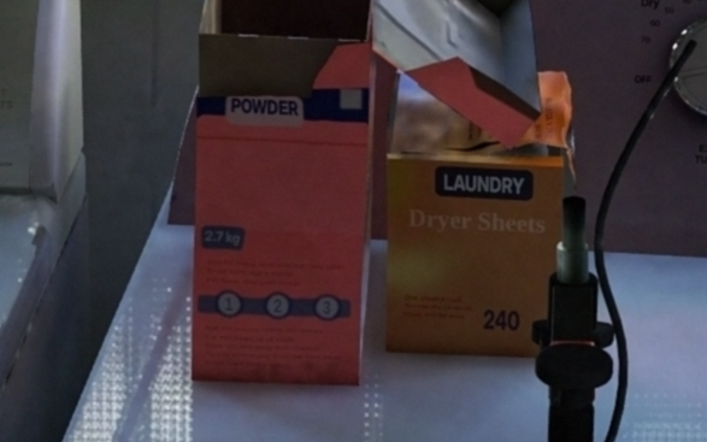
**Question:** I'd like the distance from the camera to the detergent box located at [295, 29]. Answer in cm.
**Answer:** 241cm, roughly.

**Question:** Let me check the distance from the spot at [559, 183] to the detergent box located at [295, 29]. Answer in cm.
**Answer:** The distance is about 24cm.

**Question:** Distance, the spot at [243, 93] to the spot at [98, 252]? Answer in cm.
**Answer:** They're about 68cm apart.

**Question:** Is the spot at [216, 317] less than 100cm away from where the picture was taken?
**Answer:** No.

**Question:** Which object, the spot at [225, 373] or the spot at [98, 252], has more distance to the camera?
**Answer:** Farther: the spot at [98, 252]

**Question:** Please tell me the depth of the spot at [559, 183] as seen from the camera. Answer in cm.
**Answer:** That's 226cm.

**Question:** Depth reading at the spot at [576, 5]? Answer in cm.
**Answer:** Roughly 248cm from the viewpoint.

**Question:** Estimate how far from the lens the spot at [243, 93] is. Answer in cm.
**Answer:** 219cm, roughly.

